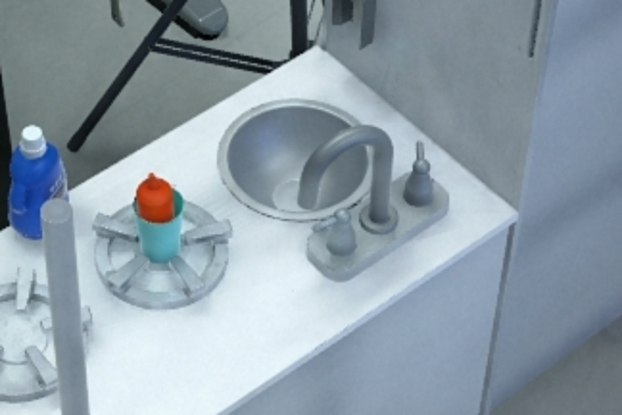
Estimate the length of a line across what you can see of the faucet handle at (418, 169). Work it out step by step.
Physical size: about 6.6 cm
Opposite edges: (418, 140), (418, 207)
Apparent size = 207 - 140 = 67 px
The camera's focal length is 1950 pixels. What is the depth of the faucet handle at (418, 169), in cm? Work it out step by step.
Depth = focal length * physical size / apparent size = 1950 * 6.6 / 67 = 192.1 cm
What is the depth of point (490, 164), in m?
1.939
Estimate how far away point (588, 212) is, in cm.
207.9
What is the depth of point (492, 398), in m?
2.214
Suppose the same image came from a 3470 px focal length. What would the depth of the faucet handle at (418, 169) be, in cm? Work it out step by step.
Depth = focal length * physical size / apparent size = 3470 * 6.6 / 67 = 341.8 cm
